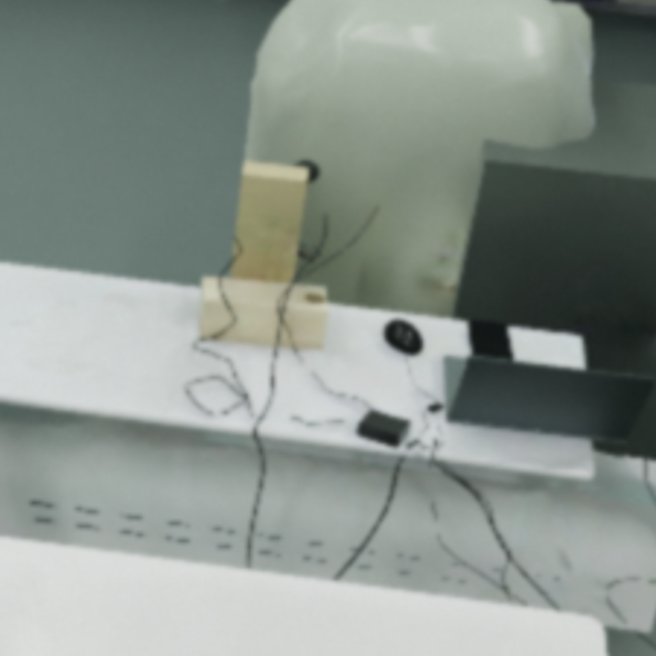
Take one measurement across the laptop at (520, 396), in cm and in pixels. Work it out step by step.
Actual span ≈ 37.6 cm
Edges: (443, 387), (640, 410)
Span in pixels = √((640 − 443)² + (410 − 387)²) = 198 px
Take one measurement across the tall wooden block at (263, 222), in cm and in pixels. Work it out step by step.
Actual span ≈ 12.5 cm
Edges: (236, 219), (300, 226)
Span in pixels = √((300 − 236)² + (226 − 219)²) = 64 px
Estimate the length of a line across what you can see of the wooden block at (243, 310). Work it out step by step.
Actual span ≈ 24.8 cm
Edges: (198, 307), (326, 318)
Span in pixels = √((326 − 198)² + (318 − 307)²) = 128 px
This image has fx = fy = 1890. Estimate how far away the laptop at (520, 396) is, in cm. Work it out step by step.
Distance = focal length × actual span ÷ span in pixels = 1890 × 37.6 ÷ 198 = 358.9 cm
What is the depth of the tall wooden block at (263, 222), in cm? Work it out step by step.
Distance = focal length × actual span ÷ span in pixels = 1890 × 12.5 ÷ 64 = 369.1 cm
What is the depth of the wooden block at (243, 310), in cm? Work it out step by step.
Distance = focal length × actual span ÷ span in pixels = 1890 × 24.8 ÷ 128 = 366.2 cm
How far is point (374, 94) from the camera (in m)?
3.91
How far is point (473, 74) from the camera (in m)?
3.87
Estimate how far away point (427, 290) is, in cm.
414.1
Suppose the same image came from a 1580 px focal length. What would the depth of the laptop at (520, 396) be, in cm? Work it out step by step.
Distance = focal length × actual span ÷ span in pixels = 1580 × 37.6 ÷ 198 = 300.0 cm
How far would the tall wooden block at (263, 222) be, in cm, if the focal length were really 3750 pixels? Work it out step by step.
Distance = focal length × actual span ÷ span in pixels = 3750 × 12.5 ÷ 64 = 732.4 cm
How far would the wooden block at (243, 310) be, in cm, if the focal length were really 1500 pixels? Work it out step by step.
Distance = focal length × actual span ÷ span in pixels = 1500 × 24.8 ÷ 128 = 290.6 cm
